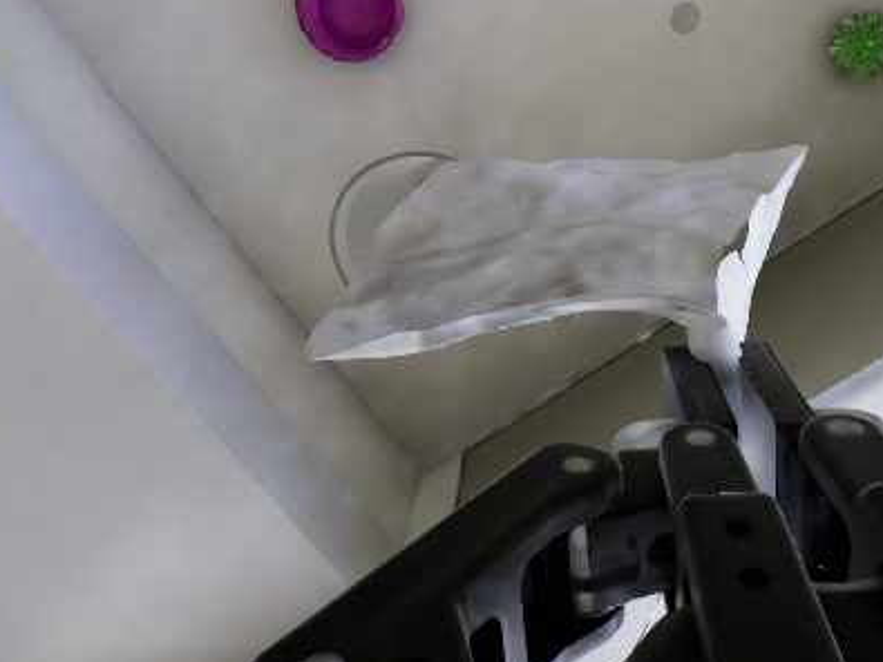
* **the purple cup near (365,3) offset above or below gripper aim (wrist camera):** Up: 75 millimetres.
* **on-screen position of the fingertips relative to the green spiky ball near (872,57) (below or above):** Below.
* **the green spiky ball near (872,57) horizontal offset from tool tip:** Right: 158 millimetres.
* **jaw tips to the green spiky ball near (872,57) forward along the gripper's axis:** 357 millimetres.
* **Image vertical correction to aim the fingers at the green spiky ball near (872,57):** Up.
